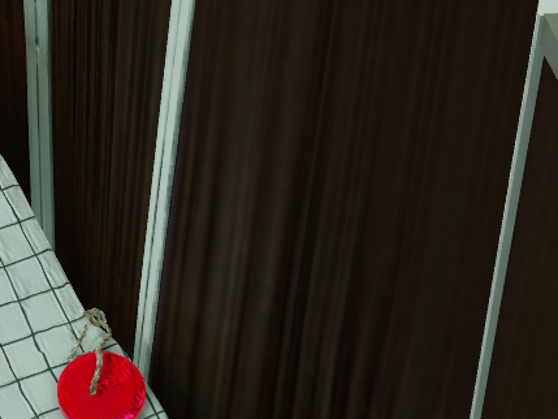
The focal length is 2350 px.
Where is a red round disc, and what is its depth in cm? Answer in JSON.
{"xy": [93, 391], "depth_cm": 245.3}
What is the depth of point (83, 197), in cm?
276.1
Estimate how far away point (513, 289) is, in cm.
169.8
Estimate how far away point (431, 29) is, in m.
1.640
